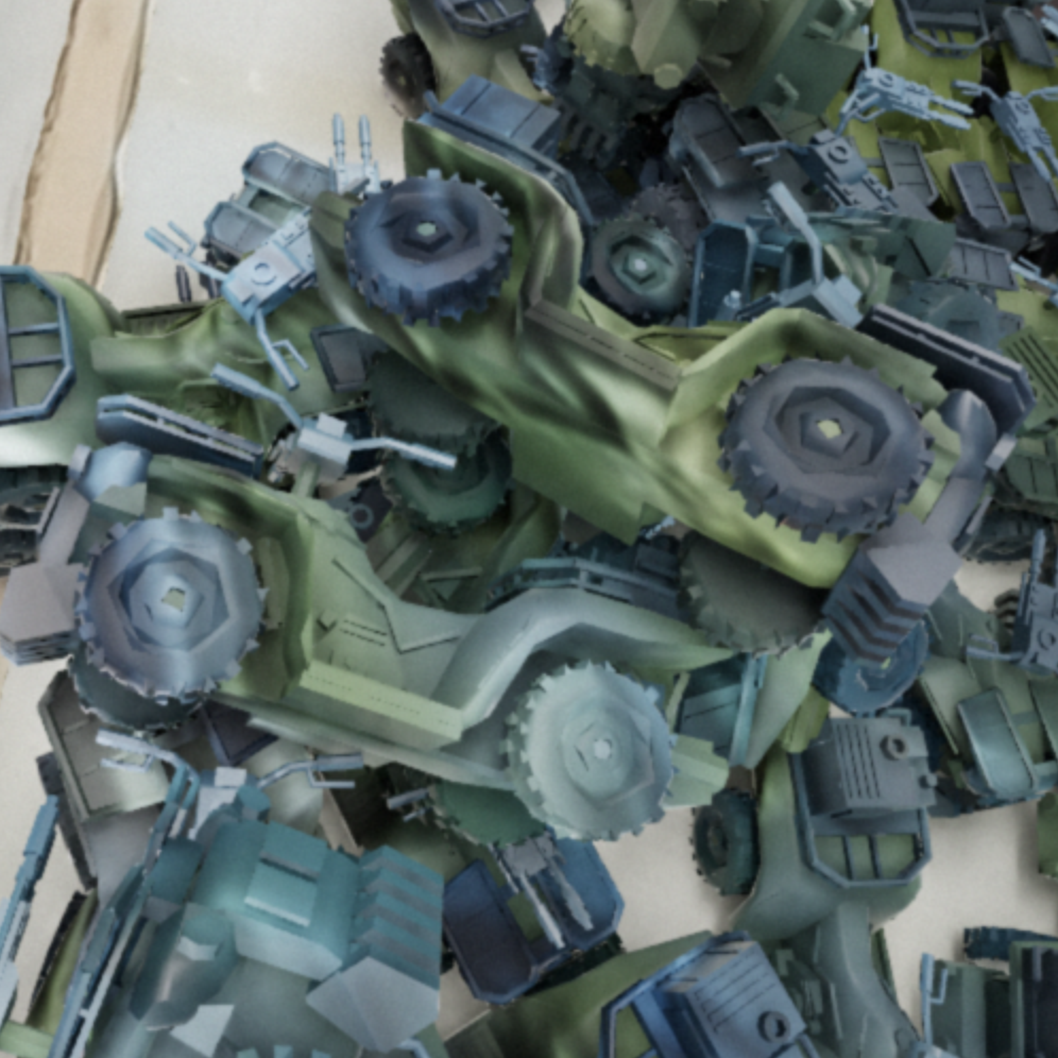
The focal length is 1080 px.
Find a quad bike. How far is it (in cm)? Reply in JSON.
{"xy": [205, 568], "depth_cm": 25.8}
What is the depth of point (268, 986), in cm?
20.6
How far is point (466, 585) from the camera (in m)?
0.364
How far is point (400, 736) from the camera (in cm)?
27.7
